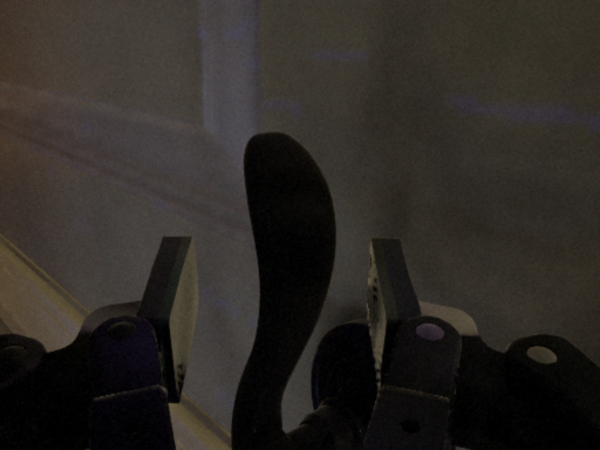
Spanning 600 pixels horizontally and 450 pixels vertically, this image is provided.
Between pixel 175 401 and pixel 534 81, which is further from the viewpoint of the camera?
pixel 534 81

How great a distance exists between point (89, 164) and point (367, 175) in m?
0.266

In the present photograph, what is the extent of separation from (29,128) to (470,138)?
444 mm

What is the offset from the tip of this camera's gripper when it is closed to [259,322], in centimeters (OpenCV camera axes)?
(-0.6, 1.5, 0.1)

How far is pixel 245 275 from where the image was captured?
0.290 m

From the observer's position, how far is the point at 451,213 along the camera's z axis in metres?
0.192

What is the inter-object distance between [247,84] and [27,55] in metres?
0.279

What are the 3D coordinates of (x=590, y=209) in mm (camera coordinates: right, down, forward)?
(69, -4, 158)

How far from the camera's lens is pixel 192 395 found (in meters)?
0.354

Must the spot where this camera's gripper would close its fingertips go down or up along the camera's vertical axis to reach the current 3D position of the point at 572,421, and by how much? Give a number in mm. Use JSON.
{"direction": "down", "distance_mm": 21}

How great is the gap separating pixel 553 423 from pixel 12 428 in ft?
0.320

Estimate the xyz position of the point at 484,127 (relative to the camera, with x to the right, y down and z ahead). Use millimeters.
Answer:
(49, -26, 178)

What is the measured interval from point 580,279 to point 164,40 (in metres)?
0.225

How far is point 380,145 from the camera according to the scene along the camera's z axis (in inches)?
8.31

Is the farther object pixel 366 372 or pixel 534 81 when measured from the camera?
pixel 366 372

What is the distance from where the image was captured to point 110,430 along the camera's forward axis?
0.319 feet

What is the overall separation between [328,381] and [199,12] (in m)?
0.163

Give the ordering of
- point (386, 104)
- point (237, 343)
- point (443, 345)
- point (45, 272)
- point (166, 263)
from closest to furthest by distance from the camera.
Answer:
point (443, 345)
point (166, 263)
point (386, 104)
point (237, 343)
point (45, 272)

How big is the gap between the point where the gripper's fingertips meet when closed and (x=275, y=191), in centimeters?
2.1

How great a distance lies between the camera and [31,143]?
52.2 centimetres

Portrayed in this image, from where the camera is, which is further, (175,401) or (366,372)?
(366,372)

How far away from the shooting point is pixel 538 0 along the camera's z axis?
160 mm

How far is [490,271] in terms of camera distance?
0.185 metres

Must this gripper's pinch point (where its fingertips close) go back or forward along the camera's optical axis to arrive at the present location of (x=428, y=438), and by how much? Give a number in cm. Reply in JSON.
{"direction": "back", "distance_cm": 7.7}

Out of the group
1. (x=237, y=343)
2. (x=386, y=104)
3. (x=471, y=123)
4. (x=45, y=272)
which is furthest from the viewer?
(x=45, y=272)

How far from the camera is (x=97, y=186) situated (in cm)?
41.5

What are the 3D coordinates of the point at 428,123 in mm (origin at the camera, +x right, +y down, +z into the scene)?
(37, -29, 194)
